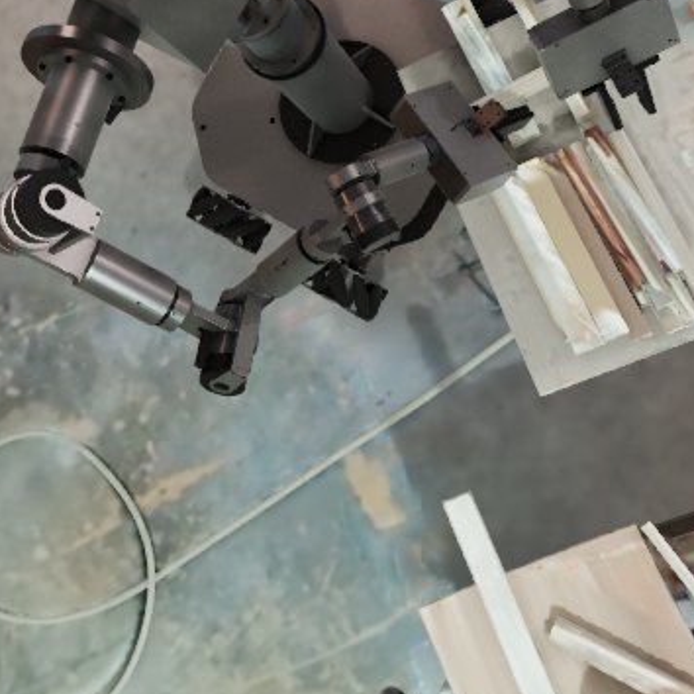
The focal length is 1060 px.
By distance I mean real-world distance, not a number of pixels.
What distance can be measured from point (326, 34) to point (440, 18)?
1.404 feet

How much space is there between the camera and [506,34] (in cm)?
144.3

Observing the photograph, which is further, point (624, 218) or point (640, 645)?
point (640, 645)

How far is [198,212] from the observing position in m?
2.26

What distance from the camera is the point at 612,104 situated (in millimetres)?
1270

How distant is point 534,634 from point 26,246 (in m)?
1.01

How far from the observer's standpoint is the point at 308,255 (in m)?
1.27

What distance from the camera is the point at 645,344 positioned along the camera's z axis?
1378mm

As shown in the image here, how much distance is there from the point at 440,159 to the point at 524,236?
16.2cm

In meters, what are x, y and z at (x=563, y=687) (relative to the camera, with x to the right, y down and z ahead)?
(0.314, 0.498, 1.722)

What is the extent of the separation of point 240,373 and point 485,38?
1.845 ft

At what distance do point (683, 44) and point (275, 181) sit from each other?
0.89 metres

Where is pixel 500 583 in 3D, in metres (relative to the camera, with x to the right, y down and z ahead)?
(0.226, 0.351, 1.719)

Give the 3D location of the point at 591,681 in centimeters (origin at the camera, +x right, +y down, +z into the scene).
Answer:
(35.2, 48.5, 171.4)

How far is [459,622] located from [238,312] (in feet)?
2.25

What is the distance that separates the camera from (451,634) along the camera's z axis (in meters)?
1.77

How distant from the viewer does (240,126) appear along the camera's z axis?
2.10 m

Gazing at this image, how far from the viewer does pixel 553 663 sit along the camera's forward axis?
172.8 centimetres

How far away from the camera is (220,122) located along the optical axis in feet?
6.93
